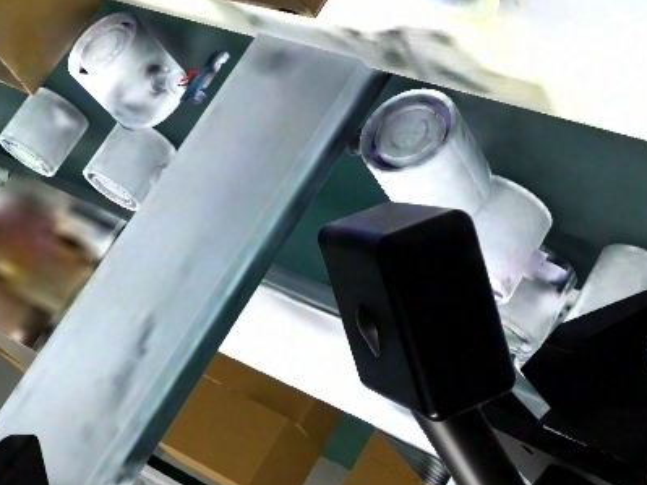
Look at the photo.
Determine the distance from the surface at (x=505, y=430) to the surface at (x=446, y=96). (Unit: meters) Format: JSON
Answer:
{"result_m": 0.307}
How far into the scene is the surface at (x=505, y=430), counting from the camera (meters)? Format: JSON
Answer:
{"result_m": 0.305}
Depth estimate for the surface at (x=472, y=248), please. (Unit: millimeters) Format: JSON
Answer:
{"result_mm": 243}
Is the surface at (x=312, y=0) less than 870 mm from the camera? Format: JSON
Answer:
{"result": true}
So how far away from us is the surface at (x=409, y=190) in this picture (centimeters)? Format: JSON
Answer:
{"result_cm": 58.3}
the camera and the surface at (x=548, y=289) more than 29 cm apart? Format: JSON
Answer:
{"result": true}
